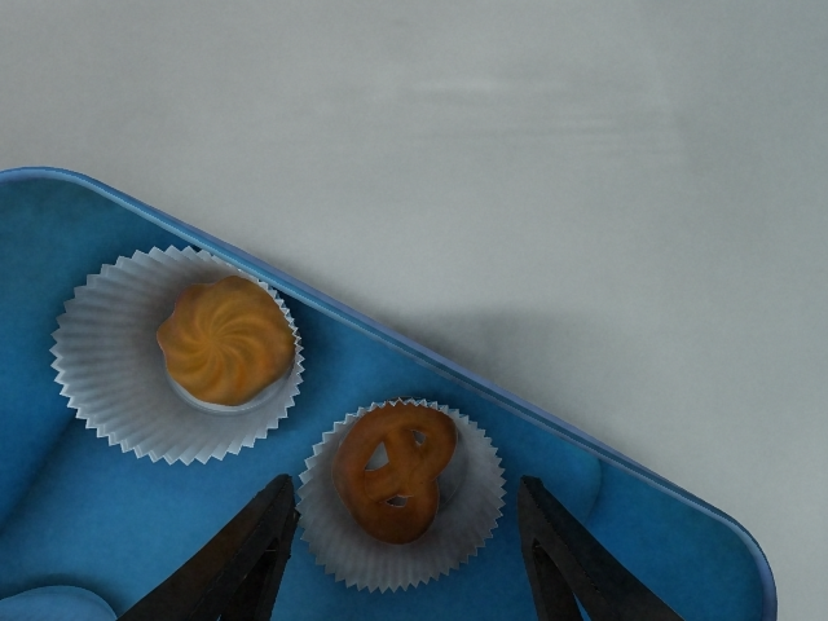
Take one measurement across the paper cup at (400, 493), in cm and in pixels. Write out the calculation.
True span ≈ 6.2 cm
Opposite edges: (298, 519), (501, 468)
Apparent span = sqrt((501 - 298)^2 + (519 - 468)^2) = 209 px
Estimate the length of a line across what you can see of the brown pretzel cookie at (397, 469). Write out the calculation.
True span ≈ 3.5 cm
Opposite edges: (336, 451), (437, 481)
Apparent span = sqrt((437 - 336)^2 + (481 - 451)^2) = 105 px
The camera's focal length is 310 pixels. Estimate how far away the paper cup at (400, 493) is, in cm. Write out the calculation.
Depth = focal length * true span / apparent span = 310 * 6.2 / 209 = 9.2 cm
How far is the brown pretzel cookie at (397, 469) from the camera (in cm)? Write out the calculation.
Depth = focal length * true span / apparent span = 310 * 3.5 / 105 = 10.3 cm
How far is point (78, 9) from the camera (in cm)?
11.6
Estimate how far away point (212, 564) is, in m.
0.058
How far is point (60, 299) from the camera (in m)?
0.085
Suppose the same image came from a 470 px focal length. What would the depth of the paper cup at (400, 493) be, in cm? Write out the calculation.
Depth = focal length * true span / apparent span = 470 * 6.2 / 209 = 13.9 cm
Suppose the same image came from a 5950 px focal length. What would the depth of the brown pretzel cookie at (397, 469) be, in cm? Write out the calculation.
Depth = focal length * true span / apparent span = 5950 * 3.5 / 105 = 198.3 cm
